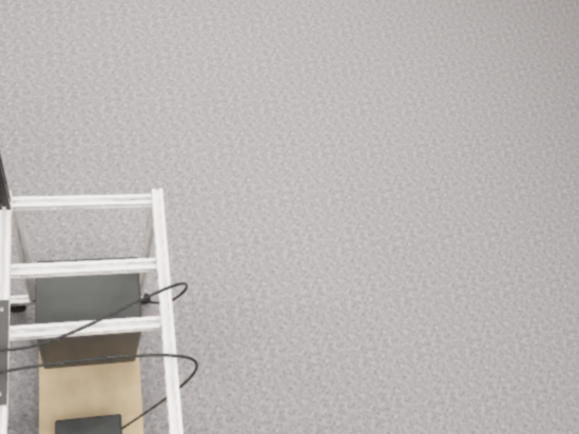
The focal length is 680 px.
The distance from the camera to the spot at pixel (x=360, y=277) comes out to 1.92 metres.
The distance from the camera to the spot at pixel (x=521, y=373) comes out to 1.92 metres.
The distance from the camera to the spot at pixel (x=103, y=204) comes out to 1.19 metres.
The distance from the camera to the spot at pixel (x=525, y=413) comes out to 1.87 metres.
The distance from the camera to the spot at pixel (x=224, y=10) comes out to 2.23 metres.
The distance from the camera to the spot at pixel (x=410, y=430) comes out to 1.77 metres.
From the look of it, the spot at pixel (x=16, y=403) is 1.55 metres from the camera.
